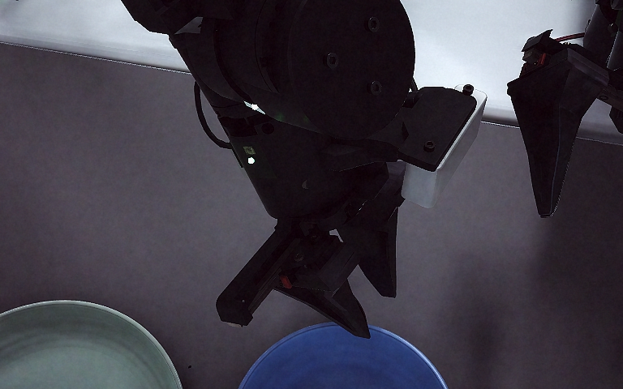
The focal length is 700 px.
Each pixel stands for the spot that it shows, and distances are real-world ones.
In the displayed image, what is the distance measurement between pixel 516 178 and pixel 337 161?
0.269 m

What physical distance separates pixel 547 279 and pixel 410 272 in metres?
0.098

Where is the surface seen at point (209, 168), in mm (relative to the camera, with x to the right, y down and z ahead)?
(-84, -21, 578)

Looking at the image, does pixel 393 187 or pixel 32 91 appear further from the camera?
pixel 32 91

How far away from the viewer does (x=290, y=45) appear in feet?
0.799

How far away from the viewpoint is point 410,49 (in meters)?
0.274

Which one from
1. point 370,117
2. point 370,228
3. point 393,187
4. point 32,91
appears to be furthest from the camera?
point 32,91

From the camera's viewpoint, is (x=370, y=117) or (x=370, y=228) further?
(x=370, y=228)

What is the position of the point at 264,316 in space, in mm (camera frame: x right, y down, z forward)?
(-34, 88, 507)

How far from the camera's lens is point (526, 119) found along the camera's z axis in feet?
1.378

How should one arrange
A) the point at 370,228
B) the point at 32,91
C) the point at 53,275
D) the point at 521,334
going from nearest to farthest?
the point at 370,228 → the point at 521,334 → the point at 53,275 → the point at 32,91

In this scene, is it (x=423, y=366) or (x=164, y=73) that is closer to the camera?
(x=423, y=366)

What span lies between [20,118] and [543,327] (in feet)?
1.524

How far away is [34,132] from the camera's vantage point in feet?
1.996

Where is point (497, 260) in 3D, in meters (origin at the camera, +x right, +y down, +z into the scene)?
(0.138, 0.049, 0.520)

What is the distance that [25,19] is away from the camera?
0.677 meters

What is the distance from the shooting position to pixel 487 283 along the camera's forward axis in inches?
20.10

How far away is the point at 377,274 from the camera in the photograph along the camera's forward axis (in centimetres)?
42.3

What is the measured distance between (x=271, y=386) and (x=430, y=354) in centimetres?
11.4

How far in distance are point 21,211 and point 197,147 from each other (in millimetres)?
150

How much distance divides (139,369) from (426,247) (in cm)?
22.4

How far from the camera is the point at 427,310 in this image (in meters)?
0.502

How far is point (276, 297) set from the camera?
51.4cm
